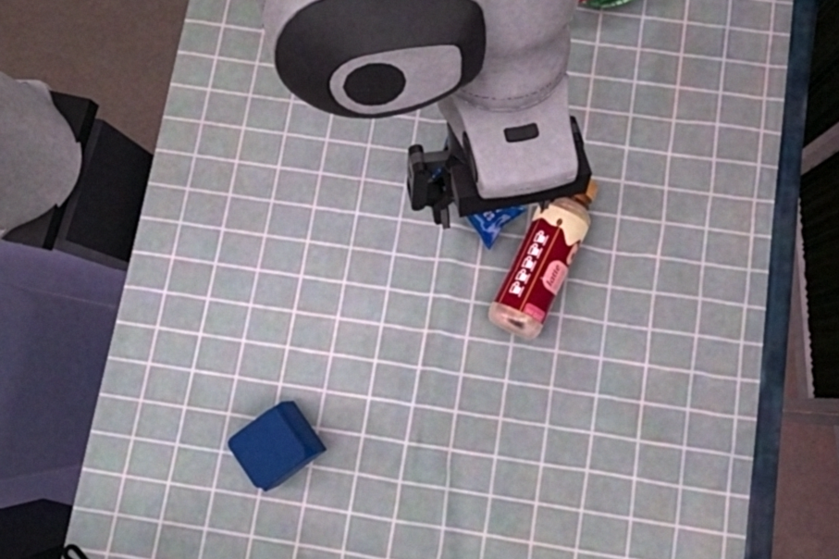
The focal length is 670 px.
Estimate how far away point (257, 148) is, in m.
0.733
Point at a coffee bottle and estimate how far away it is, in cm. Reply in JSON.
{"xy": [537, 286], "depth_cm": 64.9}
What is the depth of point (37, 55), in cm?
156.5
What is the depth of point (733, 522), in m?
0.661
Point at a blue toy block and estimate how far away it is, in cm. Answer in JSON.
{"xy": [261, 448], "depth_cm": 62.4}
